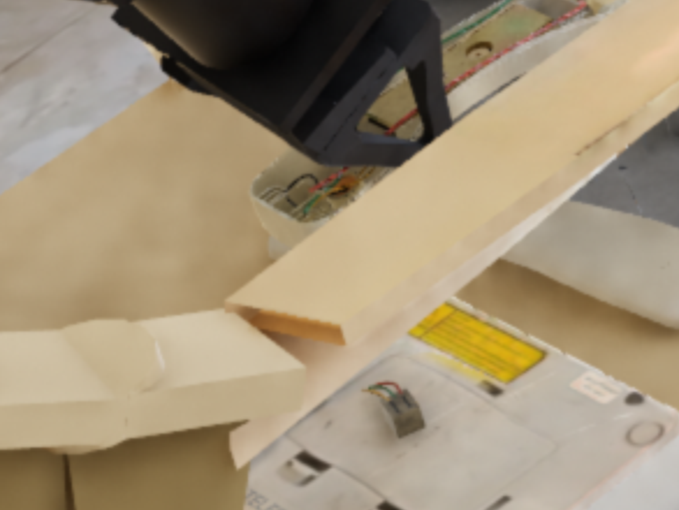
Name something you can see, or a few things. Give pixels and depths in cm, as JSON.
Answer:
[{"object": "cream handset cover", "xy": [652, 286], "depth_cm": 155.8}, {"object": "small grey connector", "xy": [406, 423], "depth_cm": 148.0}]

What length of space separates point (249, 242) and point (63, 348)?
1.629 ft

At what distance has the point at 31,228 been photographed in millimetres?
1726

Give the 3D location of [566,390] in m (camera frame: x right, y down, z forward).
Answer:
(0.082, 0.049, 1.482)

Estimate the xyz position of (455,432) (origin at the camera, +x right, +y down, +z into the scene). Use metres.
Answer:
(0.042, 0.064, 1.478)

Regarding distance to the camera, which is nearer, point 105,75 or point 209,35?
point 209,35

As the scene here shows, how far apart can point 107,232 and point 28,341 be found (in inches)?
20.74

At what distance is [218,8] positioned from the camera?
1.39m

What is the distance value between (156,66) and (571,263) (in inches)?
42.93

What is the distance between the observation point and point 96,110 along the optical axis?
2609 mm

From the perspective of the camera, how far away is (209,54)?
1.41 metres

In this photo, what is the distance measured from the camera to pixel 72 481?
1191 mm

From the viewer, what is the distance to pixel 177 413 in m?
1.17

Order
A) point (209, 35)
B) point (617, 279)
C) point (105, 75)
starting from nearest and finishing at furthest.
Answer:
point (209, 35) < point (617, 279) < point (105, 75)

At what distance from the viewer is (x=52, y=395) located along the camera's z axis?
115.2cm

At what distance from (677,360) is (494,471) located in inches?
4.63

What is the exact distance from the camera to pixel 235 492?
1228mm
